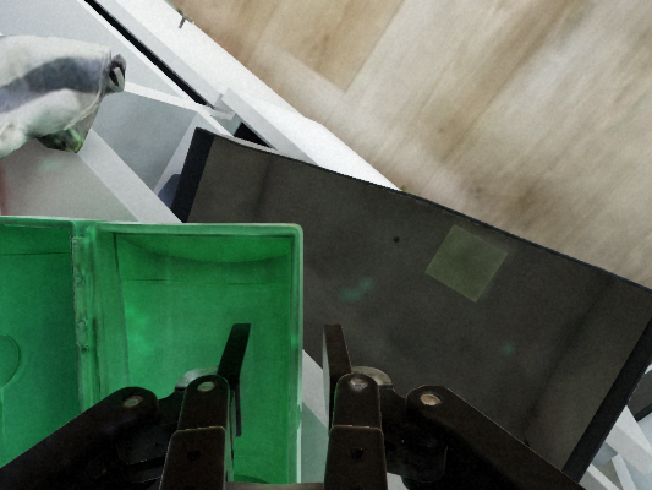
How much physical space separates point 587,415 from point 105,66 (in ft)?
1.100

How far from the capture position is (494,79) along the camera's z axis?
0.687m

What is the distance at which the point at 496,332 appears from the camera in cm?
34.1

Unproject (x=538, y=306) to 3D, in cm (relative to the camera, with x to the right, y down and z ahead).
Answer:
(16.3, 4.8, 32.9)

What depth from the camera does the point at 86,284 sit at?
0.147 metres

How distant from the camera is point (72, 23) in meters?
0.497

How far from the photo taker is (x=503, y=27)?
26.53 inches

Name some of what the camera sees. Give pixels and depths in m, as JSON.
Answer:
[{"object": "note", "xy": [475, 261], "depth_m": 0.343}, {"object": "striped cloth", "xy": [69, 85], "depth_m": 0.219}]

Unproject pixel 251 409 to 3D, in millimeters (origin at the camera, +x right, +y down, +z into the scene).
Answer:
(-35, 76, 189)

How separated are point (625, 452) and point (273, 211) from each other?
35.8 centimetres

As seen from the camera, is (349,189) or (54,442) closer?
(54,442)

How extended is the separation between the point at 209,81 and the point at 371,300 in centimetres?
30.4

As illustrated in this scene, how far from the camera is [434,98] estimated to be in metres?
0.726

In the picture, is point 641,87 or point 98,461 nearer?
point 98,461

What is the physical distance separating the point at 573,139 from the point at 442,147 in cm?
19.2

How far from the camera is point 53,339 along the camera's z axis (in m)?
0.213

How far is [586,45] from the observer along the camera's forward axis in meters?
0.634

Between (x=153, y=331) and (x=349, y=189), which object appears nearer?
(x=153, y=331)
